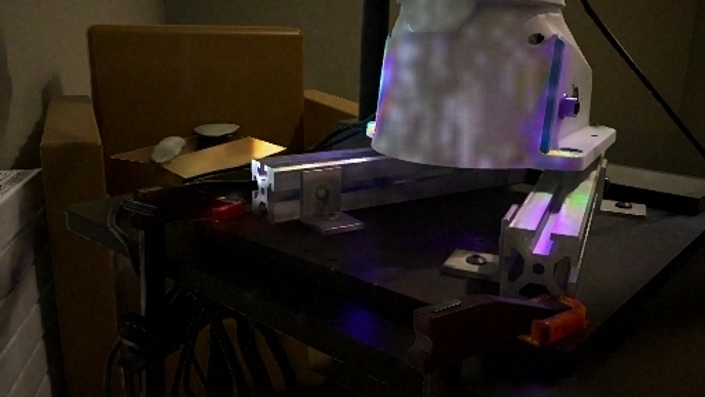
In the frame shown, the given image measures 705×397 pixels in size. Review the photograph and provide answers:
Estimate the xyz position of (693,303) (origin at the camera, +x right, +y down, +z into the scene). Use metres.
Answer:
(0.214, 0.066, 0.401)

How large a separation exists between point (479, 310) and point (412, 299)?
8.1cm

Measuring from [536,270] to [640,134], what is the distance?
0.754 meters

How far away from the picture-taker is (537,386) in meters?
0.305

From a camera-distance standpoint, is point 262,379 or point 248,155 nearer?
point 262,379

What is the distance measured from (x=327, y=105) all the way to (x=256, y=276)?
1282mm

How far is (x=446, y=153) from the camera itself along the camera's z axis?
42.5cm

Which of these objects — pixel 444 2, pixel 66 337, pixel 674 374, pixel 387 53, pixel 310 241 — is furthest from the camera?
pixel 66 337

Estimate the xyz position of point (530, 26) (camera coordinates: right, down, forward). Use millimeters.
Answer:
(116, -112, 415)

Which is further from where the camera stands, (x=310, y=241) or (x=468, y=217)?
(x=468, y=217)

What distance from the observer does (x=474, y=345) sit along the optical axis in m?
0.291

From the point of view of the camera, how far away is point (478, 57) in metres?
0.416

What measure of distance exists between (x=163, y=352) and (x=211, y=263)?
83 millimetres

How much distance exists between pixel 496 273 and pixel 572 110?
0.139 metres

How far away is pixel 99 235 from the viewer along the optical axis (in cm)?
51.6

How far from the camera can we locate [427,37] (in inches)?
16.86

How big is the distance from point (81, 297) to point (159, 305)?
2.645 feet

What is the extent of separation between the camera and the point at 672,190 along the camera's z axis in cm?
55.1

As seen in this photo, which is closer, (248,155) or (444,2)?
(444,2)

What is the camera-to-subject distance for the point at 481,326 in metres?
0.291

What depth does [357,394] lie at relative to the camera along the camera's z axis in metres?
0.466

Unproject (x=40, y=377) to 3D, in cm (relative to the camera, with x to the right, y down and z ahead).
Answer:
(-56.9, 32.5, 116.4)

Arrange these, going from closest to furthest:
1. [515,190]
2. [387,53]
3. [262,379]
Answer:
1. [387,53]
2. [262,379]
3. [515,190]
